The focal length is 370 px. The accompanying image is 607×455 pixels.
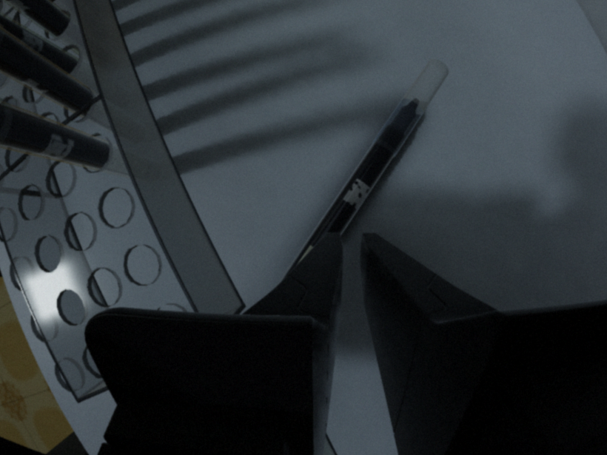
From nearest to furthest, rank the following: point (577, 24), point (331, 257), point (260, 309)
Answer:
point (260, 309) → point (331, 257) → point (577, 24)

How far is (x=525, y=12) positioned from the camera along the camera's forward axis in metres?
0.140

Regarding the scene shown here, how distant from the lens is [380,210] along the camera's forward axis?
143 millimetres

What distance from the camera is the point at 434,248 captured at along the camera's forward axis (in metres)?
0.143

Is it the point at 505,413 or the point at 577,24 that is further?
the point at 577,24

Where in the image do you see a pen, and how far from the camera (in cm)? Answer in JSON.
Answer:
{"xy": [354, 195], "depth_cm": 13.4}

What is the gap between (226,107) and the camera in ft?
0.477

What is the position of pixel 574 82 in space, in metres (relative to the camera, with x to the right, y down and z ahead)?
(0.132, -0.072, 0.139)

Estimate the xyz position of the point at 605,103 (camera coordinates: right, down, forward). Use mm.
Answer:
(152, -64, 138)

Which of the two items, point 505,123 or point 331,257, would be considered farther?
point 505,123

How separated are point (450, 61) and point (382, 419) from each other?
15.8 centimetres

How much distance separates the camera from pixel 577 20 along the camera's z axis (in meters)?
0.138

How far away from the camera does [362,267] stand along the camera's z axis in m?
0.107

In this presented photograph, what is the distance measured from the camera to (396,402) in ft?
0.246

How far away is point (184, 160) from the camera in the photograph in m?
0.146

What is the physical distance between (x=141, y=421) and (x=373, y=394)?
123mm

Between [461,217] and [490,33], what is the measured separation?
0.089m

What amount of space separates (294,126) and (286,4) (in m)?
0.058
